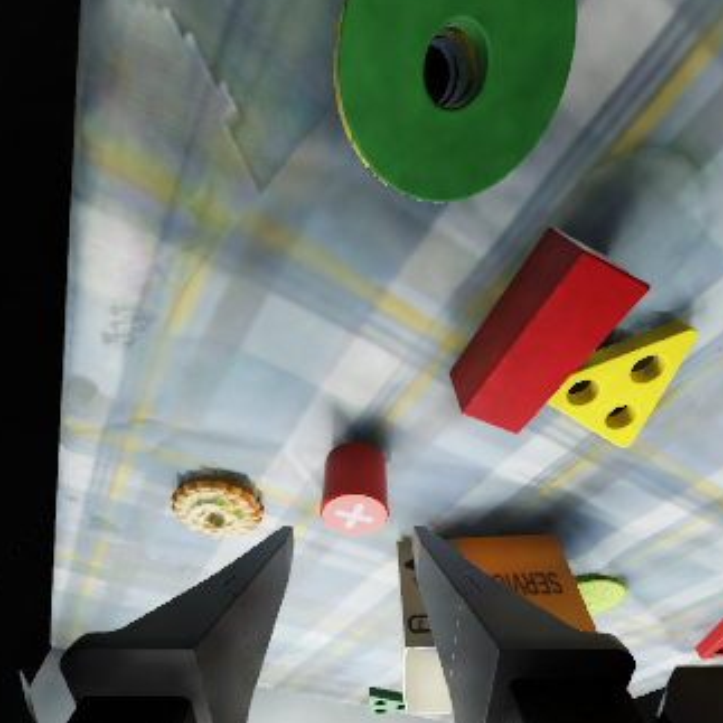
Longest visible extent of the red block? 58 mm
Longest visible extent of the red cylinder? 39 mm
How much is the width of the red block? 33 mm
